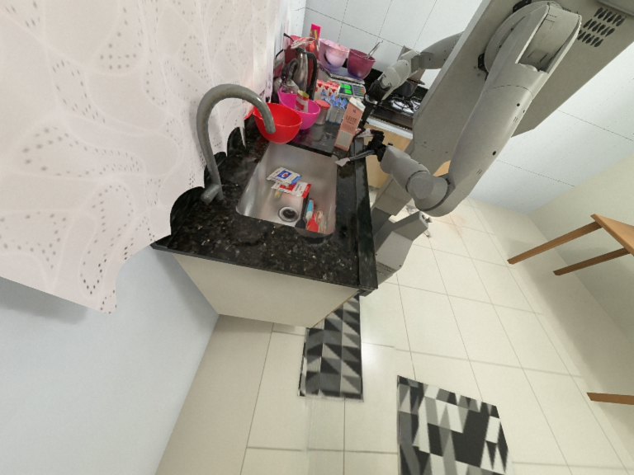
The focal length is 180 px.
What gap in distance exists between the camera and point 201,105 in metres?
0.368

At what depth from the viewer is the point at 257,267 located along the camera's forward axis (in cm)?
48.7

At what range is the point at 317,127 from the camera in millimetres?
1011

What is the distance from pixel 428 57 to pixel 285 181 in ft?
3.286

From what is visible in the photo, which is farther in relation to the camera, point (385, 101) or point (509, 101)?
point (385, 101)

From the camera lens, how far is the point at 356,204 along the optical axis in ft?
2.345

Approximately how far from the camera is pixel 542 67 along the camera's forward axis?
0.473 meters

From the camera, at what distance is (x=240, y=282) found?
0.613 m

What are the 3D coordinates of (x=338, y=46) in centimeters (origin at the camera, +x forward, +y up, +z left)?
(132.4, 137.1, -15.7)

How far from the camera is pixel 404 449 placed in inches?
39.84

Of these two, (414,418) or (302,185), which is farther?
(414,418)

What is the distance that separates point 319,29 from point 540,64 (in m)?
1.267

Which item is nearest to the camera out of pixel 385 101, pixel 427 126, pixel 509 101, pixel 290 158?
pixel 509 101

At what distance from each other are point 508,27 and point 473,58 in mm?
91

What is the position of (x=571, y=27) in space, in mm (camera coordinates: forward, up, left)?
(419, 477, -579)

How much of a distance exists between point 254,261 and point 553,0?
1054 mm

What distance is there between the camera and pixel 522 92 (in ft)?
1.479

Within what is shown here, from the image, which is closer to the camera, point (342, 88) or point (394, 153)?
point (394, 153)

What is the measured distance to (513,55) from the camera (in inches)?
17.89

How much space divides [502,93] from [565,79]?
346mm

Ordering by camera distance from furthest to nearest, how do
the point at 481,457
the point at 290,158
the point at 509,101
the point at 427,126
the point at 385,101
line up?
the point at 385,101
the point at 481,457
the point at 290,158
the point at 427,126
the point at 509,101

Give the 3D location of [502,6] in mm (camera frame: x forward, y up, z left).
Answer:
(523, 656, -525)

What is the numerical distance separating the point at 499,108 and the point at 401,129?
136.2 centimetres
